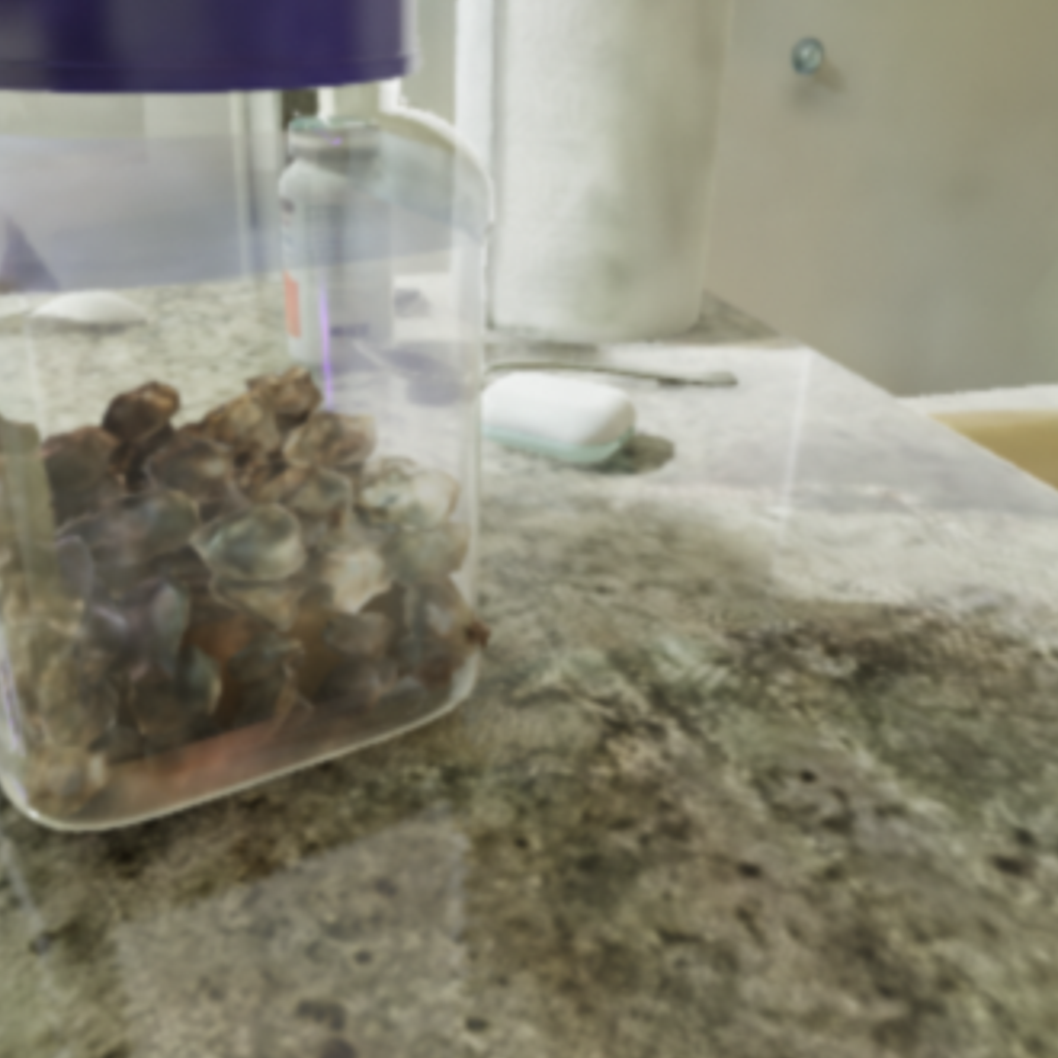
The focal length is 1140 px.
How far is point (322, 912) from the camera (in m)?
0.227
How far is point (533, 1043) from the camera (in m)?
0.201
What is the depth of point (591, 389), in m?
0.442
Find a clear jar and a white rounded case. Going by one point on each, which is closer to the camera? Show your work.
Clear jar: pixel (264, 530), depth: about 22.9 cm
White rounded case: pixel (562, 431), depth: about 42.1 cm
Comparison: 22.9 < 42.1
Answer: clear jar
